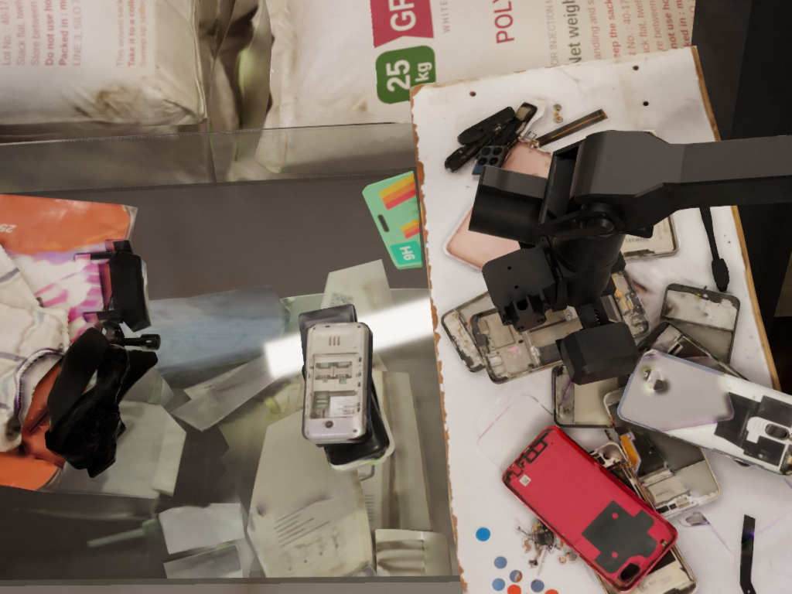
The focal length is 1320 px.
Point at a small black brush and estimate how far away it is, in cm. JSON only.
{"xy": [718, 264], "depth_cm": 131.6}
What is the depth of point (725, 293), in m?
1.31
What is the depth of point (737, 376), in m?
1.25
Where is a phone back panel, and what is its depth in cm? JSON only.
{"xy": [677, 399], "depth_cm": 124.5}
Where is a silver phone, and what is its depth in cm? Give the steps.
Position in the image: (338, 376)
Edges: (304, 381), (371, 384)
Size in pixels = √((371 − 304)² + (384 − 381)²) = 67 px
Real size ≈ 6.5 cm
Distance = focal length × real size ÷ size in pixels = 1320 × 6.5 ÷ 67 = 128.1 cm
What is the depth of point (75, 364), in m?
1.30
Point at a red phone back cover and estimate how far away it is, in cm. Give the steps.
Position in the image: (577, 501)
Edges: (525, 448), (653, 566)
Size in pixels = √((653 − 525)² + (566 − 448)²) = 174 px
Real size ≈ 16.2 cm
Distance = focal length × real size ÷ size in pixels = 1320 × 16.2 ÷ 174 = 122.9 cm
